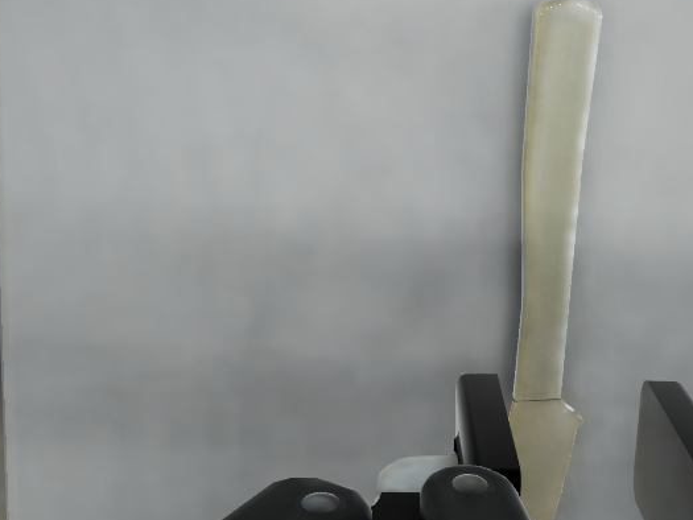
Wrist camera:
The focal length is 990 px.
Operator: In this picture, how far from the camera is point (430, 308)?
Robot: 19.8 cm
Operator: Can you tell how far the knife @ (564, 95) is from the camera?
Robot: 17.2 cm
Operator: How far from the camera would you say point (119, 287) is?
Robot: 20.0 cm
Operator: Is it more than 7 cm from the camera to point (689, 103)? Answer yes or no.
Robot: Yes
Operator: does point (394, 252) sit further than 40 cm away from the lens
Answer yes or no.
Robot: No
